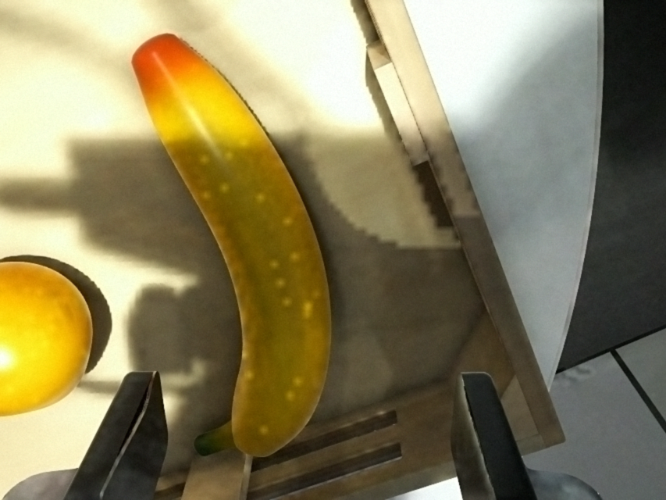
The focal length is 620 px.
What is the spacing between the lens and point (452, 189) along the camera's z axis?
18.6cm

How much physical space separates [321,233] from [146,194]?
6.9cm

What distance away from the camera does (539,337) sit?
0.896 ft

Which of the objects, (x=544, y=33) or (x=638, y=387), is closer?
(x=544, y=33)

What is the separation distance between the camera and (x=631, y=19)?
91.5cm

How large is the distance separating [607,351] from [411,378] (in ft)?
3.367

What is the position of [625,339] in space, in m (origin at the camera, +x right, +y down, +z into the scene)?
(0.553, 0.169, 1.166)

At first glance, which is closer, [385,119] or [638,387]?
[385,119]

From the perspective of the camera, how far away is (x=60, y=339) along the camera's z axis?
220 millimetres

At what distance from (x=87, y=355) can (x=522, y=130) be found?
186mm

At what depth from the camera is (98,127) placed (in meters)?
0.227

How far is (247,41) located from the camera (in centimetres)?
21.3

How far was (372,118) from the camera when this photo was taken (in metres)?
0.225

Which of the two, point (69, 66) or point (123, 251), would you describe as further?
point (123, 251)

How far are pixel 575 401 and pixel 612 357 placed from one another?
4.62 inches

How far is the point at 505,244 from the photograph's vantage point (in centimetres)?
25.3

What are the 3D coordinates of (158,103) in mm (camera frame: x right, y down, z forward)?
(-56, -47, 198)

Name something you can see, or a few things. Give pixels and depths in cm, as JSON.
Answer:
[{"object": "yellow round fruit", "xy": [14, 352], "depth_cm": 21.1}, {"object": "yellow banana", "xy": [283, 240], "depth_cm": 21.3}]
